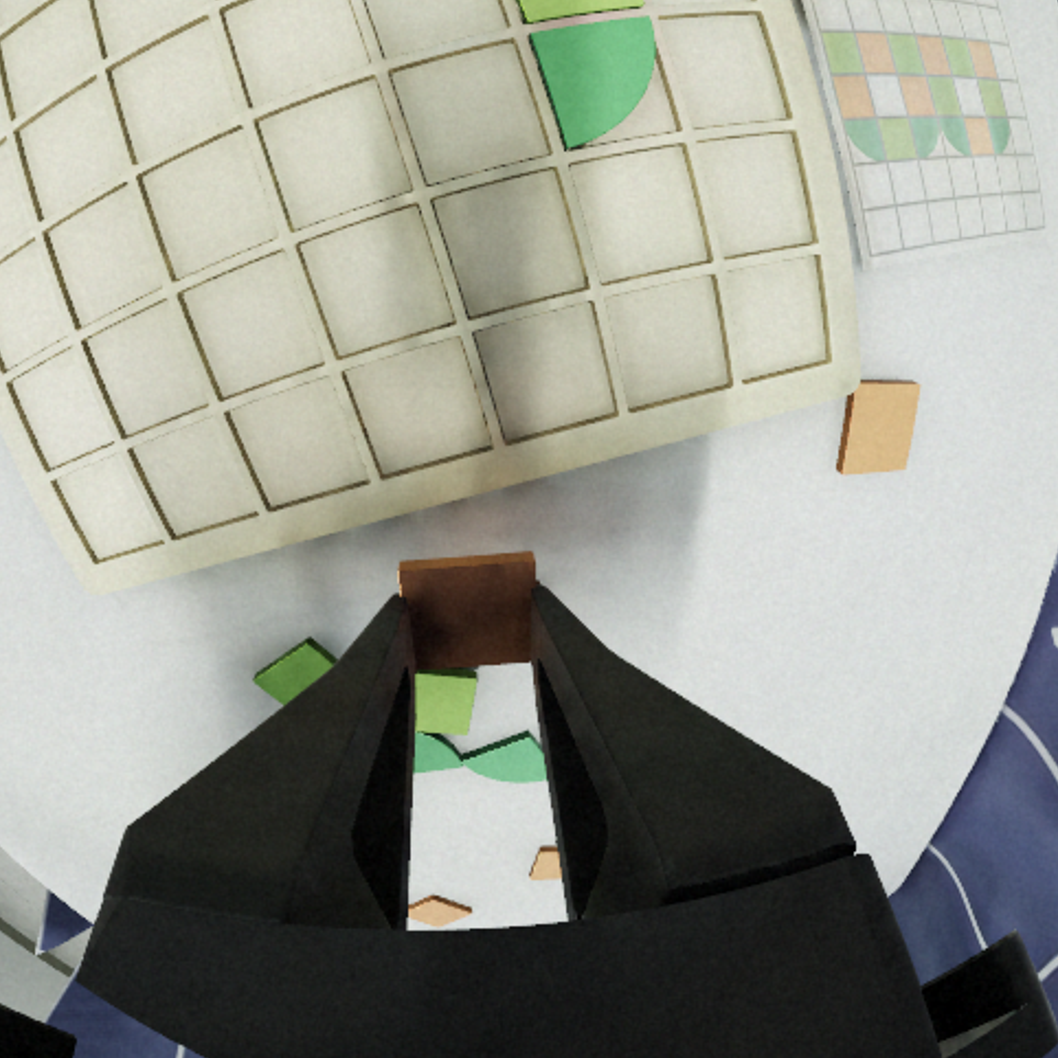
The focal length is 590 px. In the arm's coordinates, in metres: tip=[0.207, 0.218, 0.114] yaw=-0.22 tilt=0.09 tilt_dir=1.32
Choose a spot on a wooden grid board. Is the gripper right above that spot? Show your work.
Wooden grid board: pixel (288, 200)
Spot straight below the gripper: (465, 530)
Offset right in the picture ~ -0.032 m
Offset up in the picture ~ 0.083 m
Picture right, in the arm's axes = (cos(yaw), sin(yaw)) = (cos(-0.22), sin(-0.22)) = (0.976, -0.218)
Picture up, in the arm's axes = (-sin(yaw), cos(yaw)) = (0.218, 0.976)
Move = offset right * picture right + offset up * picture up = -0.032 * (0.976, -0.218) + 0.083 * (0.218, 0.976) = (-0.013, 0.088) m
New position = tip + move = (0.207, 0.218) + (-0.013, 0.088) = (0.194, 0.306) m
Length of the move = sqrt((-0.013)**2 + 0.088**2) = 0.089 m
Lined up (within 0.02 m)? 0.089 >= 0.02, so no
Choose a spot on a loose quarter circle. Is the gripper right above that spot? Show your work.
Loose quarter circle: pixel (525, 758)
Spot straight below the gripper: (465, 530)
Offset right in the picture ~ 0.015 m
Offset up in the picture ~ -0.086 m
Picture right, in the arm's axes = (cos(yaw), sin(yaw)) = (cos(-0.22), sin(-0.22)) = (0.976, -0.218)
Picture up, in the arm's axes = (-sin(yaw), cos(yaw)) = (0.218, 0.976)
Move = offset right * picture right + offset up * picture up = 0.015 * (0.976, -0.218) + (-0.086) * (0.218, 0.976) = (-0.004, -0.087) m
New position = tip + move = (0.207, 0.218) + (-0.004, -0.087) = (0.203, 0.131) m
Length of the move = sqrt((-0.004)**2 + (-0.087)**2) = 0.087 m
Lined up (within 0.02 m)? 0.087 >= 0.02, so no
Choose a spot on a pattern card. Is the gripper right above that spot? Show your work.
Pattern card: pixel (912, 25)
Spot straight below the gripper: (465, 530)
Offset right in the picture ~ 0.129 m
Offset up in the picture ~ 0.139 m
Picture right, in the arm's axes = (cos(yaw), sin(yaw)) = (cos(-0.22), sin(-0.22)) = (0.976, -0.218)
Picture up, in the arm's axes = (-sin(yaw), cos(yaw)) = (0.218, 0.976)
Move = offset right * picture right + offset up * picture up = 0.129 * (0.976, -0.218) + 0.139 * (0.218, 0.976) = (0.156, 0.108) m
New position = tip + move = (0.207, 0.218) + (0.156, 0.108) = (0.363, 0.326) m
Length of the move = sqrt(0.156**2 + 0.108**2) = 0.190 m
Lined up (within 0.02 m)? 0.190 >= 0.02, so no
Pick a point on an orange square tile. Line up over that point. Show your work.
Orange square tile: pixel (874, 409)
Spot straight below the gripper: (465, 530)
Offset right in the picture ~ 0.114 m
Offset up in the picture ~ 0.030 m
Picture right, in the arm's axes = (cos(yaw), sin(yaw)) = (cos(-0.22), sin(-0.22)) = (0.976, -0.218)
Picture up, in the arm's axes = (-sin(yaw), cos(yaw)) = (0.218, 0.976)
Move = offset right * picture right + offset up * picture up = 0.114 * (0.976, -0.218) + 0.030 * (0.218, 0.976) = (0.118, 0.004) m
New position = tip + move = (0.207, 0.218) + (0.118, 0.004) = (0.325, 0.222) m
Length of the move = sqrt(0.118**2 + 0.004**2) = 0.118 m
Lined up before the move (within 0.02 m)? 0.118 >= 0.02, so no
